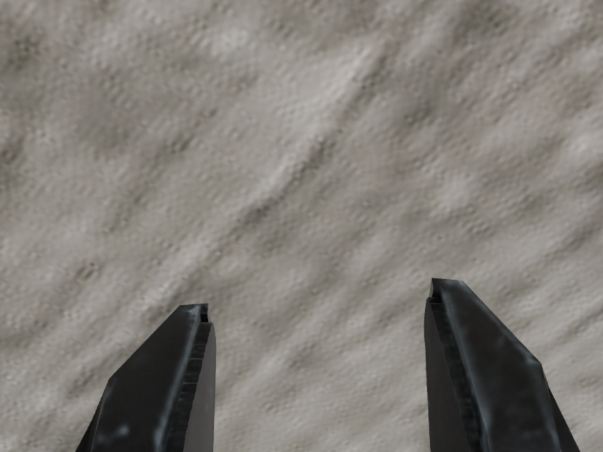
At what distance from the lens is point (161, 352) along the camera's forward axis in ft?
0.314

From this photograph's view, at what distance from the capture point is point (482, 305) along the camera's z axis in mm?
98

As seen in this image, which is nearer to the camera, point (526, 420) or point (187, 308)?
point (526, 420)

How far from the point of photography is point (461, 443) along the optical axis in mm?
81

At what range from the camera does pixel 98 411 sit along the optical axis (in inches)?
3.48

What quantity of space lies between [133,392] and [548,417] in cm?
3.9

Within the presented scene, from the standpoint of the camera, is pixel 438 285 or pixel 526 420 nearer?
pixel 526 420

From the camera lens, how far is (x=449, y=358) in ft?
0.295

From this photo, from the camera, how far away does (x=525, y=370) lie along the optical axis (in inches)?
3.39

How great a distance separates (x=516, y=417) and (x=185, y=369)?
0.034 metres

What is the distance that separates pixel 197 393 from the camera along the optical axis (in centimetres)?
9.1

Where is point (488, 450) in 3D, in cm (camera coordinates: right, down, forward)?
(1.6, 1.9, 7.6)

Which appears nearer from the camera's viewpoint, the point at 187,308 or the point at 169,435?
the point at 169,435

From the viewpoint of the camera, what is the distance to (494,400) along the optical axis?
0.267 ft

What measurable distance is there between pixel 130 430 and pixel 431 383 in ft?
0.114

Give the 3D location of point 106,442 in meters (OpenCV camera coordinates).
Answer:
(-0.017, 0.019, 0.080)

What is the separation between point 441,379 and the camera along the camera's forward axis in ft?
0.303

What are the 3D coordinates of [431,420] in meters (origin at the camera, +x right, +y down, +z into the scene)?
(0.014, 0.021, 0.099)
